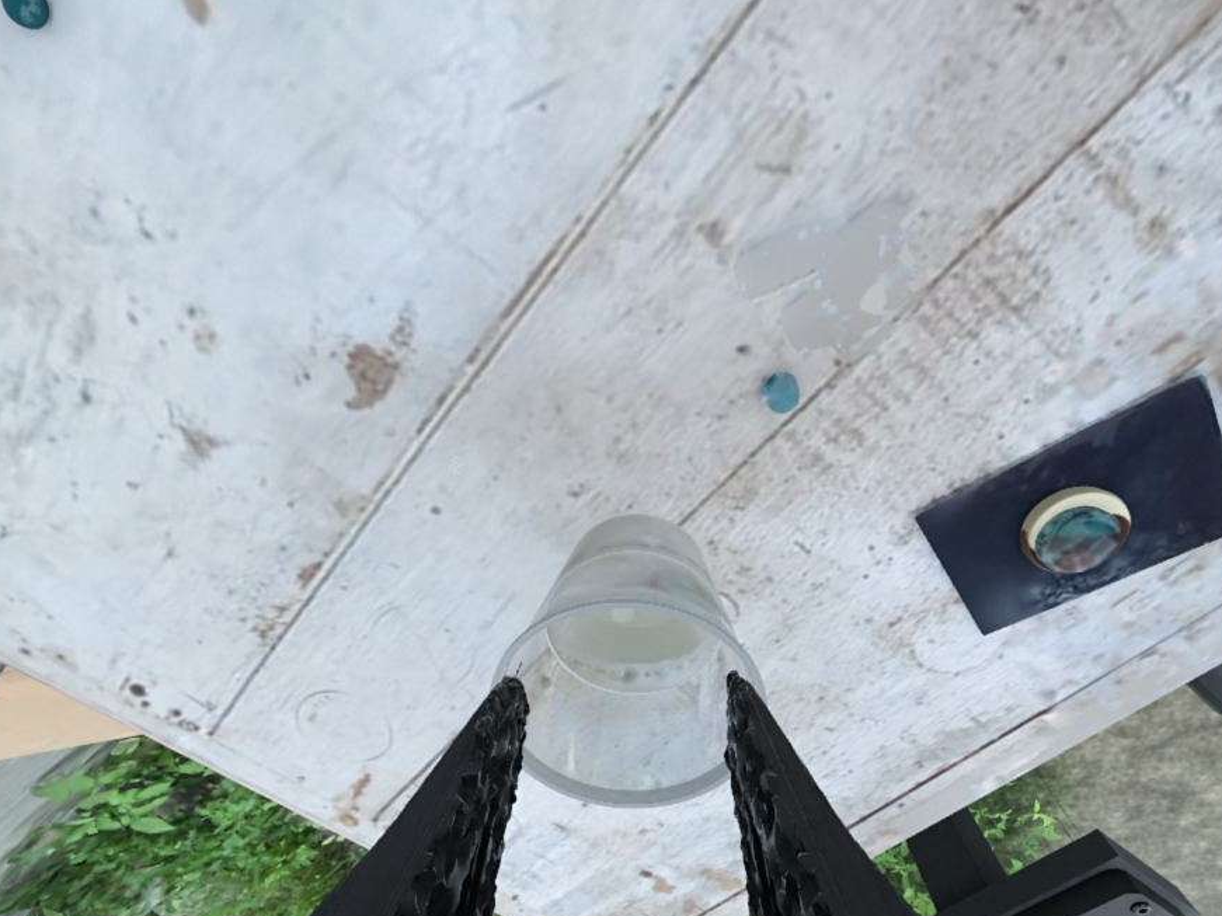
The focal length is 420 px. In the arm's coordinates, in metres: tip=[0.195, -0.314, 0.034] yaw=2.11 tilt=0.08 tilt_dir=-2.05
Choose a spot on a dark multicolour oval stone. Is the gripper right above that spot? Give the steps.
Dark multicolour oval stone: pixel (1061, 550)
Spot straight below the gripper: (639, 481)
Gap right in the image ≈ 0.173 m
Gap up in the image ≈ -0.021 m
Image right, in the arm's axes = (cos(yaw), sin(yaw)) = (cos(2.11), sin(2.11)) = (-0.513, 0.858)
Image up, in the arm's axes = (-sin(yaw), cos(yaw)) = (-0.858, -0.513)
Move = gap right × image right + gap up × image up = 0.173 × (-0.513, 0.858) + (-0.021) × (-0.858, -0.513) = (-0.071, 0.159) m
New position = tip + move = (0.195, -0.314) + (-0.071, 0.159) = (0.124, -0.155) m
Distance to move = √((-0.071)² + 0.159²) = 0.174 m
Lined up (within 0.02 m)? 0.174 ≥ 0.02, so no
